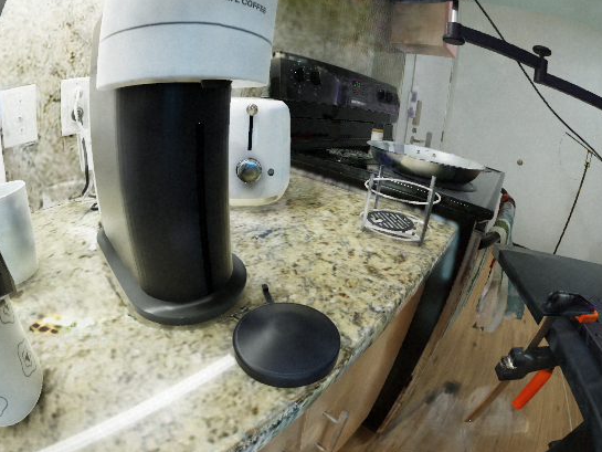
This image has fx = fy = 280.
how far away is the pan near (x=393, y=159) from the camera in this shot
573 mm
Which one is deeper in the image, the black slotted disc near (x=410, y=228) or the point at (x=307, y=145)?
The point at (x=307, y=145)
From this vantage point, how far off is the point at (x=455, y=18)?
331 mm
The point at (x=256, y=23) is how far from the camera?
147 mm
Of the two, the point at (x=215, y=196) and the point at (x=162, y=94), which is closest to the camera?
The point at (x=162, y=94)
